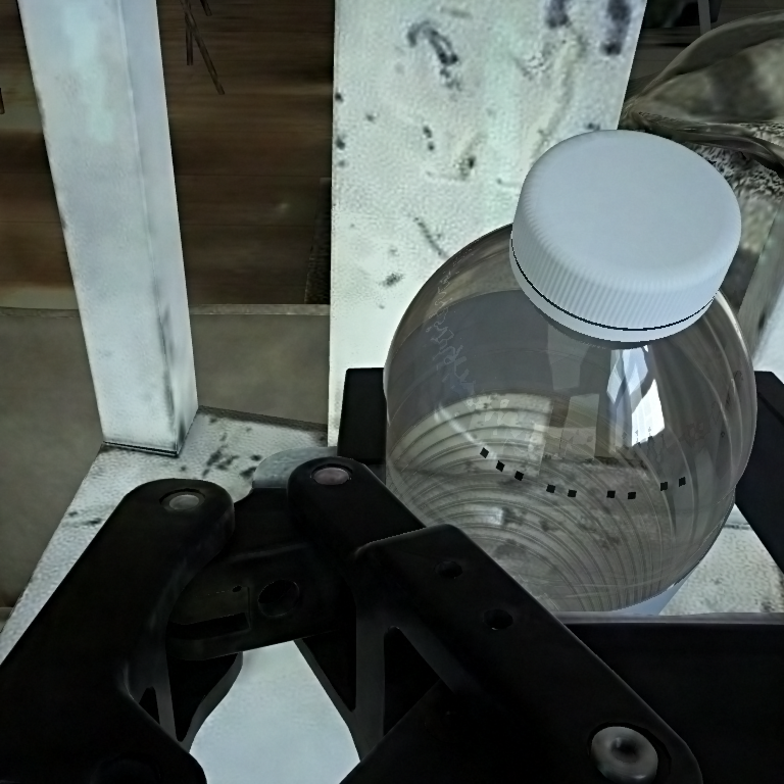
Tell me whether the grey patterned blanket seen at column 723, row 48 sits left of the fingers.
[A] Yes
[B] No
B
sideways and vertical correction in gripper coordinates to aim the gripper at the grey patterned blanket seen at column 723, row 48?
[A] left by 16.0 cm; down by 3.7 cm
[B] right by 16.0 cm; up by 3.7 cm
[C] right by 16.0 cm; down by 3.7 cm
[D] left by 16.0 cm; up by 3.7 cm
B
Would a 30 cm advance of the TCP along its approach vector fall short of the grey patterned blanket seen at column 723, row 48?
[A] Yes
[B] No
A
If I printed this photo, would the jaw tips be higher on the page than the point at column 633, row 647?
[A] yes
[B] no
A
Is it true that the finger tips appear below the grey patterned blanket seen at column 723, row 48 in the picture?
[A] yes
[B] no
A
